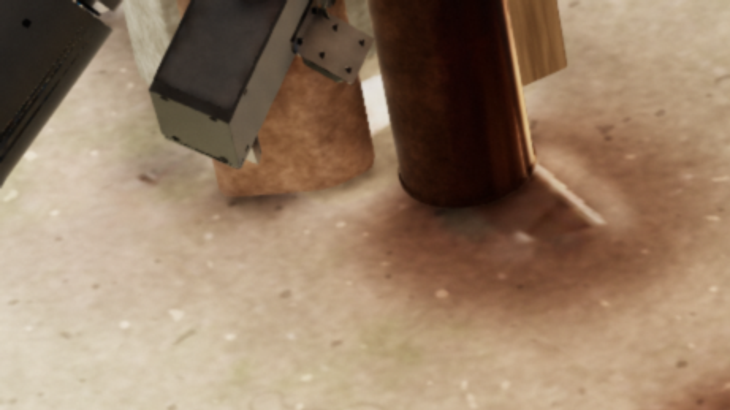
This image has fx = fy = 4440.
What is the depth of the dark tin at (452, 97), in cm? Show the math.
Physical span ≈ 9.6 cm
Opposite edges: (388, 109), (522, 84)
Span in pixels = sqrt((522 - 388)^2 + (109 - 84)^2) = 136 px
Distance = focal length * physical span / span in pixels = 4440 * 9.6 / 136 = 313.4 cm
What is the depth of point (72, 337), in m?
3.08
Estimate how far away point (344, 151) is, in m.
3.16
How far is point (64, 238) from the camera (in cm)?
317.7
